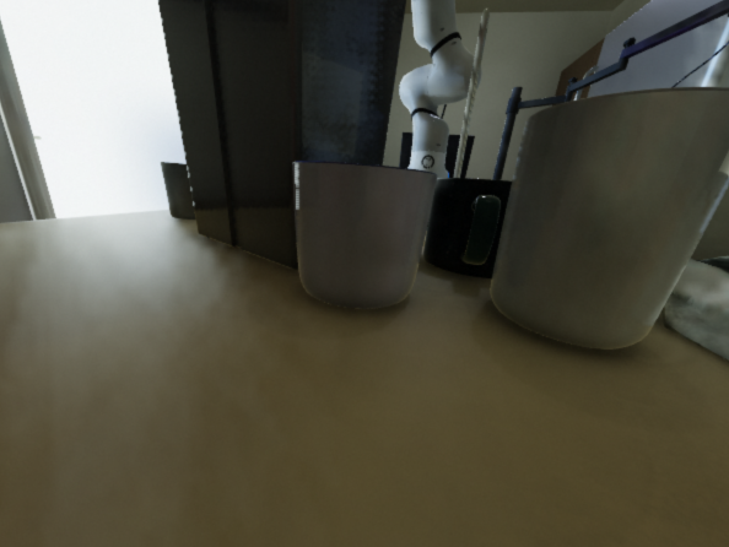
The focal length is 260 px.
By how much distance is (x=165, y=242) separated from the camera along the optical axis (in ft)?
0.903

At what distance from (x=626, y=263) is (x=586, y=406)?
0.069 metres

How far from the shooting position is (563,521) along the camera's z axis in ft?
0.215

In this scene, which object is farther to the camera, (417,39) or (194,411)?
(417,39)

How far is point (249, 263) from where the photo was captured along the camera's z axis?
23.3cm

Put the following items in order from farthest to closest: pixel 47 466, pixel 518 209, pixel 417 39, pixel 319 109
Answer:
pixel 417 39, pixel 319 109, pixel 518 209, pixel 47 466

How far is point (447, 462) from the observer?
7.7cm

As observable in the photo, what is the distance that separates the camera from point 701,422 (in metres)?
0.100

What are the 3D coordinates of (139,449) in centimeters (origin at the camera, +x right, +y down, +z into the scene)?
(-6.3, 4.9, 7.2)

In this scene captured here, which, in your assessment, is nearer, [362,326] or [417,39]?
[362,326]

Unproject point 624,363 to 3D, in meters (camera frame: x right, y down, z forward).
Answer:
(0.130, 0.045, 0.133)

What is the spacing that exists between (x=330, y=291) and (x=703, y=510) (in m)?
0.151

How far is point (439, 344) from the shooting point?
13.5cm

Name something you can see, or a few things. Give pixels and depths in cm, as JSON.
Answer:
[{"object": "light grey mug", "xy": [633, 178], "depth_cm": 11.1}]

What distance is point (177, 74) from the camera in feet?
0.834

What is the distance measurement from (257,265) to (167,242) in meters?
0.129

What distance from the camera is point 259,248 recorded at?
0.244 meters

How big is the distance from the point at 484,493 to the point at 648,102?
154 millimetres
